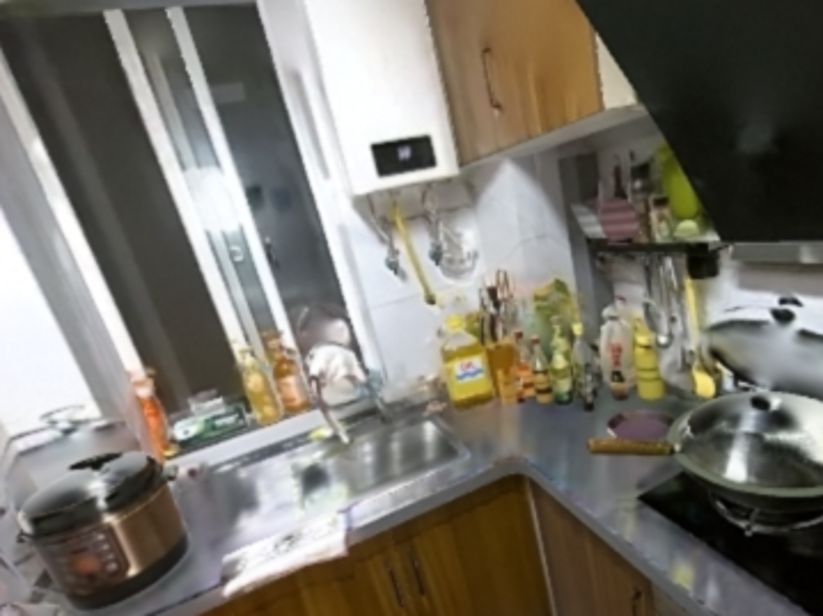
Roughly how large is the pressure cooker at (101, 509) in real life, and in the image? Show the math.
True span ≈ 34.0 cm
Opposite edges: (68, 467), (158, 579)
Span in pixels = √((158 - 68)² + (579 - 467)²) = 144 px
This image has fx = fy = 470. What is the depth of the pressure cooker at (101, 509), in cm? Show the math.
Distance from the camera = focal length · true span / span in pixels = 470 · 34.0 / 144 = 111.0 cm
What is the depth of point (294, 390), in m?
1.67
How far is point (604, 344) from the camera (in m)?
1.58
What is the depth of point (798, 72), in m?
0.76
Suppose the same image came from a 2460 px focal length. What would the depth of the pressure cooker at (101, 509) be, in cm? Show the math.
Distance from the camera = focal length · true span / span in pixels = 2460 · 34.0 / 144 = 580.8 cm
